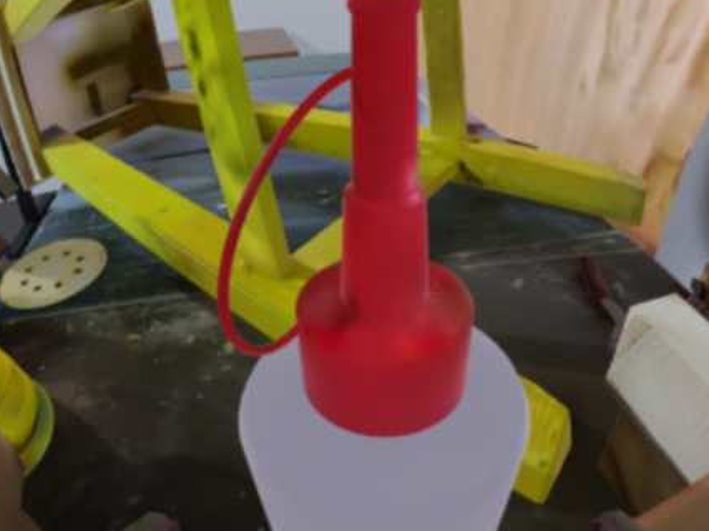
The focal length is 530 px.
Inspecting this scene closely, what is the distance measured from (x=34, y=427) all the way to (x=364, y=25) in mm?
334

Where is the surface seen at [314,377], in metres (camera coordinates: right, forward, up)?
(-0.007, 0.087, -0.019)

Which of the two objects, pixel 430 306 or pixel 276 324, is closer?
pixel 430 306

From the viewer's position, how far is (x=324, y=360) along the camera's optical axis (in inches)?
3.24

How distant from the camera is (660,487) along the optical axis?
0.214 metres

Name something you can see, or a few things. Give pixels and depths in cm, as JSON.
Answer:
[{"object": "yellow wooden stool", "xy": [75, 95], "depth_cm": 66.3}, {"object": "yellow sanding disc", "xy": [7, 289], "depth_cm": 42.9}]

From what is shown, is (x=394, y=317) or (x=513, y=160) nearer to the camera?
(x=394, y=317)

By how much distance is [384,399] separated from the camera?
82mm

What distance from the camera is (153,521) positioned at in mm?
86

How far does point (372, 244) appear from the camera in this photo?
77 millimetres

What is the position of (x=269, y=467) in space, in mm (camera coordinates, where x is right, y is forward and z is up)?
(-15, 88, -36)

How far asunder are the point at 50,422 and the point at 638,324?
1.152ft

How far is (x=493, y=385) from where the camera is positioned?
0.099 meters

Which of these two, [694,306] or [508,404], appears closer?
[508,404]

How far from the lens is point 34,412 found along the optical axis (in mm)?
288

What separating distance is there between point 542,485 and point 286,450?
19.4cm

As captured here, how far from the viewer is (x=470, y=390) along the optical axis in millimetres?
96

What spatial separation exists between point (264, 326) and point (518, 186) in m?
0.318
